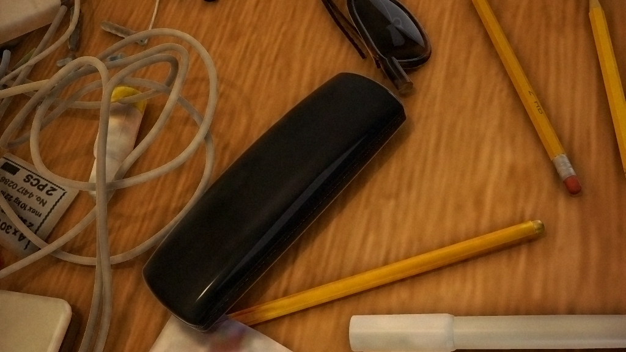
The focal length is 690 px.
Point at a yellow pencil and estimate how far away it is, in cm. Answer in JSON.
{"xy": [348, 285], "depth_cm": 32.6}
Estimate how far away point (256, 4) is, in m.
0.461
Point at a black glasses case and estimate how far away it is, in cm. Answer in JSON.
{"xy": [200, 273], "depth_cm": 32.8}
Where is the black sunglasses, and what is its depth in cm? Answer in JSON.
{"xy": [382, 32], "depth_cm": 39.1}
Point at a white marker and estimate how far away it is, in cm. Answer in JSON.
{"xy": [607, 328], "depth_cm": 27.8}
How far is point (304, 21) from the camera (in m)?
0.439
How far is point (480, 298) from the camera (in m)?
0.314
